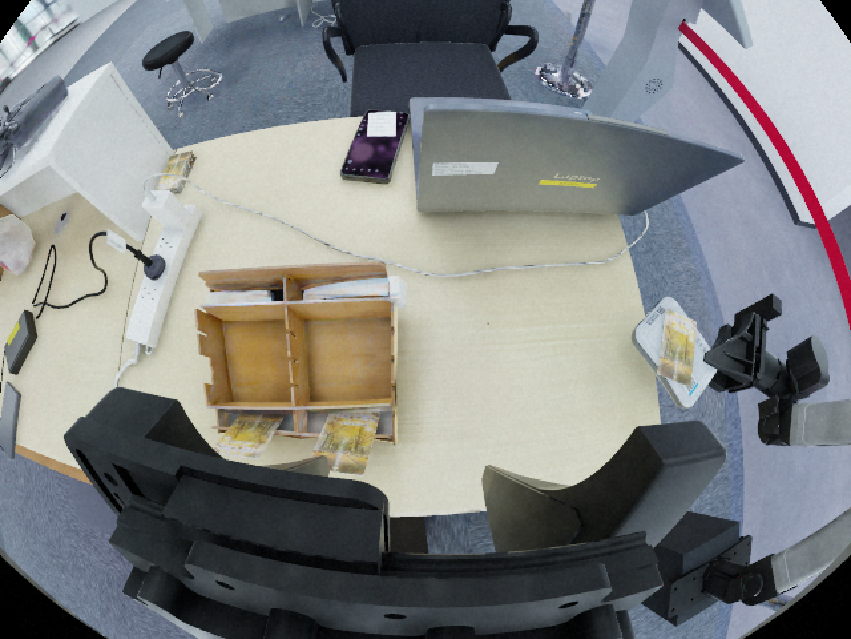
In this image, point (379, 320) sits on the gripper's left.
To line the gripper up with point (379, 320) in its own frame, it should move 3.8 cm left and 2.7 cm down.
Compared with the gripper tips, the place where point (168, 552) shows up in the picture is lower.
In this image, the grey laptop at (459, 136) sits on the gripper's right.
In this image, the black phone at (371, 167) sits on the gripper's left.
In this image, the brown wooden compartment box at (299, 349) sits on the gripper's left.
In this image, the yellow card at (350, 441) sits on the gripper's left.
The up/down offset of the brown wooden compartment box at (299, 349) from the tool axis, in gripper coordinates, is 4.5 cm down.
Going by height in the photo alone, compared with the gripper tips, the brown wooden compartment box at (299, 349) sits higher.
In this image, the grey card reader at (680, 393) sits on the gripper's right.
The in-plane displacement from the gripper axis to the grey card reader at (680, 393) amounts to 30.3 cm right and 8.8 cm down.
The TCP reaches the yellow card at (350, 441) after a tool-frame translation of 6.3 cm left, 11.2 cm down and 12.5 cm forward.
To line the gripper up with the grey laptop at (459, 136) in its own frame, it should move 3.8 cm right and 15.2 cm up.
